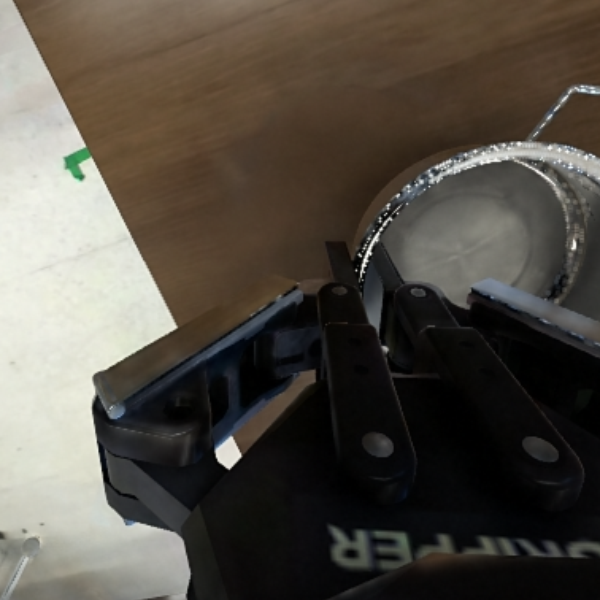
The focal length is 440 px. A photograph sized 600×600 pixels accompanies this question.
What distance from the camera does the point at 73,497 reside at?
1400mm

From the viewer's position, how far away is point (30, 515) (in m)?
1.44

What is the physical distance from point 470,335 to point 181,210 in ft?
0.50

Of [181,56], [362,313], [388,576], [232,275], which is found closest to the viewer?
[388,576]

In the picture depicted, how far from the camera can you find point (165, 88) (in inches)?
7.05

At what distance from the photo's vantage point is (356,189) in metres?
0.21

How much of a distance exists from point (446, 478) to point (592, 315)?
0.427 feet

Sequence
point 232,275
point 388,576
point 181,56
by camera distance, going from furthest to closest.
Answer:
point 232,275 > point 181,56 > point 388,576

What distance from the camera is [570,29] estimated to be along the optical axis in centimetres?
17.7

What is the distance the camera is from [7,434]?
4.159 ft

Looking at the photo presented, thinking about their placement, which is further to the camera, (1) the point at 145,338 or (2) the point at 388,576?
(1) the point at 145,338

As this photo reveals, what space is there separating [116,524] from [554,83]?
1641 mm

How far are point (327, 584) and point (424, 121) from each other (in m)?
0.18

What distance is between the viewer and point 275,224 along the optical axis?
0.708 feet

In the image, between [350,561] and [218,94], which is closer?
[350,561]

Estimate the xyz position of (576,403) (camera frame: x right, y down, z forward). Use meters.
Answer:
(0.062, 0.022, 0.115)

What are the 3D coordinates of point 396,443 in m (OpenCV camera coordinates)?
(0.014, 0.021, 0.077)

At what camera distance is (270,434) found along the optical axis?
86mm

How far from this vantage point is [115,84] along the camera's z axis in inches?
6.97

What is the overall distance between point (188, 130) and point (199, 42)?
0.126 feet

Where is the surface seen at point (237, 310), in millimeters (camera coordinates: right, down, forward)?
(-16, 1, 108)

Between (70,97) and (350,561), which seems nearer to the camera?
(350,561)

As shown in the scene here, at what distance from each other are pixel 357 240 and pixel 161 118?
10.5cm
